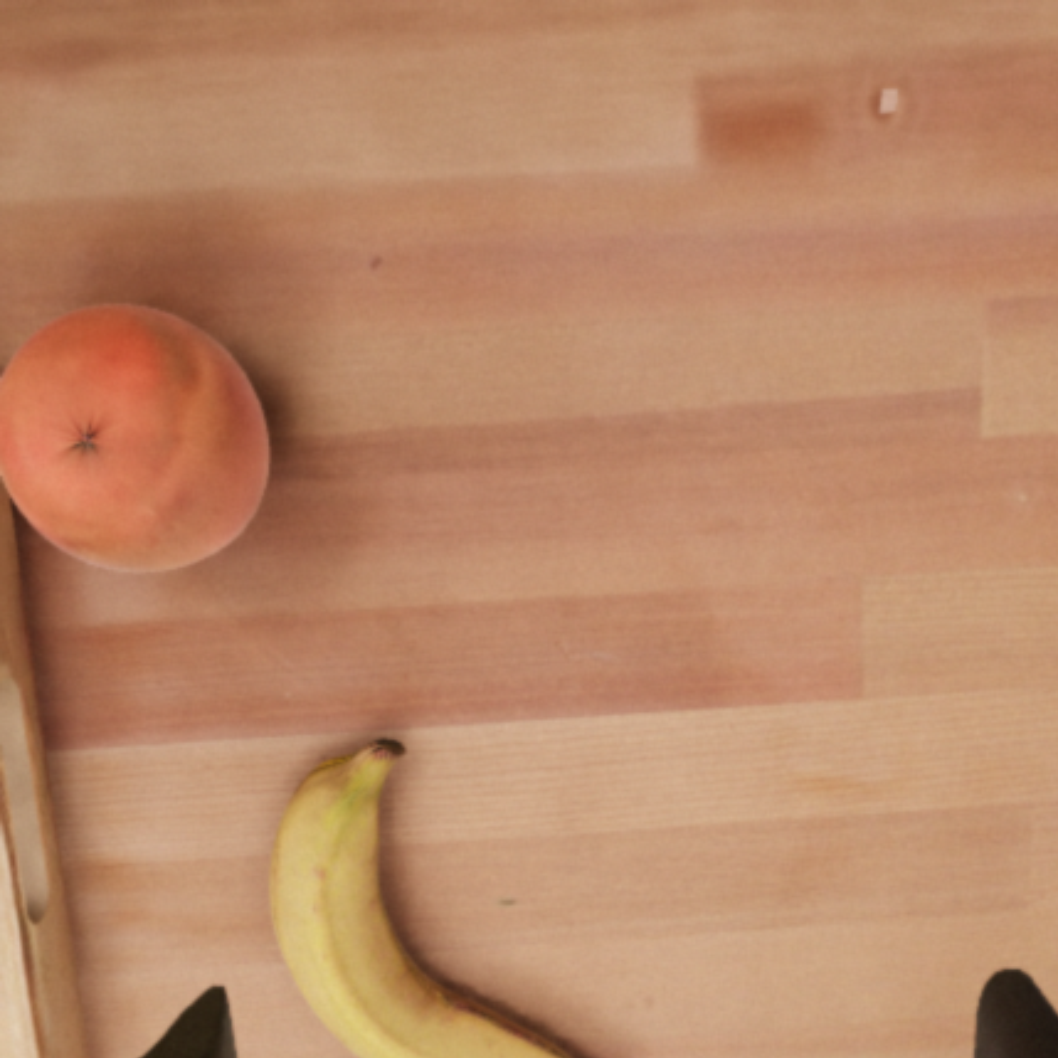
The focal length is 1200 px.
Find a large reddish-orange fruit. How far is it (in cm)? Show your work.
Pixel: (80, 445)
Opposite edges: (134, 305), (134, 571)
Size in pixels = 571 − 305 = 266 px
Actual size ≈ 7.2 cm
Distance = focal length × actual size / size in pixels = 1200 × 7.2 / 266 = 32.5 cm
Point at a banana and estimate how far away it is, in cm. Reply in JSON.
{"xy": [368, 970], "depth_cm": 40.2}
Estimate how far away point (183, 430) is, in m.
0.315
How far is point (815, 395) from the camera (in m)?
0.386
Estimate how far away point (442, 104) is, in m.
0.356
